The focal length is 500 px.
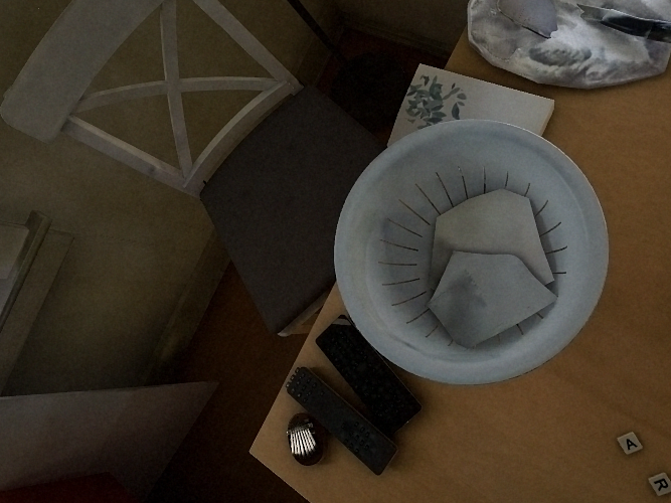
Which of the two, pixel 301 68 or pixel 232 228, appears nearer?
pixel 232 228

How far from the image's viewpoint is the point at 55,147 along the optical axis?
1006 millimetres

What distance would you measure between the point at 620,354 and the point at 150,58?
105.6 cm

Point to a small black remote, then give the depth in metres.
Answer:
(357, 427), 0.646 metres

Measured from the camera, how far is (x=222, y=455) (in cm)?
159.1

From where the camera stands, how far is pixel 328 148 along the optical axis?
40.05 inches

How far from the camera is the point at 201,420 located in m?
1.636

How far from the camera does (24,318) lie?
1.107m

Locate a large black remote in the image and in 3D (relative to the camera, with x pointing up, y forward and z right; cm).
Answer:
[386,409], at (-20.2, 63.6, 6.5)

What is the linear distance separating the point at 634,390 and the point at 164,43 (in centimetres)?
87.9

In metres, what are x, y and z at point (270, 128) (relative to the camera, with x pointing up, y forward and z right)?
(0.271, 1.082, -0.144)

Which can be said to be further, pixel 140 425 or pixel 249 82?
pixel 140 425

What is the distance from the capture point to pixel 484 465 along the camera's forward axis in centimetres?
60.7

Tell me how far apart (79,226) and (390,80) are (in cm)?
95.5

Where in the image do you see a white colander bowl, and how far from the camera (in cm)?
(424, 358), 49.6 cm

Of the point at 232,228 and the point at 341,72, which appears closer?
the point at 232,228

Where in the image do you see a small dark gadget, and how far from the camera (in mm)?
(310, 439), 671 mm

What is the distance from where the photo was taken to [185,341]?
166.5 cm

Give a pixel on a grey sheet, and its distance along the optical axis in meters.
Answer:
(488, 242), 0.610 meters

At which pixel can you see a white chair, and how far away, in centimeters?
(267, 239), 104.5 centimeters

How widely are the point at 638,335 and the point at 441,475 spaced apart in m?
0.287

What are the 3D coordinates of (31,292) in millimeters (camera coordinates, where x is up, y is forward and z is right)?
(-89, 1091, -669)

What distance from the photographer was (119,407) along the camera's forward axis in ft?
4.294
